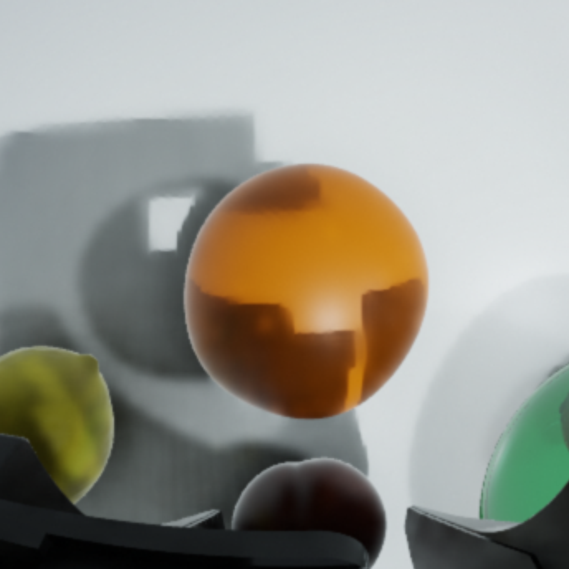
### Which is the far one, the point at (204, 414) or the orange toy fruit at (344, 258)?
The point at (204, 414)

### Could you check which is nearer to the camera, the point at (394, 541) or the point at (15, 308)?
The point at (15, 308)

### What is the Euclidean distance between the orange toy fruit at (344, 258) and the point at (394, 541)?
145 millimetres

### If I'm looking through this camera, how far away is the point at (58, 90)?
158 millimetres

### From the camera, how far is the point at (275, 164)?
172 millimetres

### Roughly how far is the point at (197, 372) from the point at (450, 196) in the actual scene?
123 millimetres

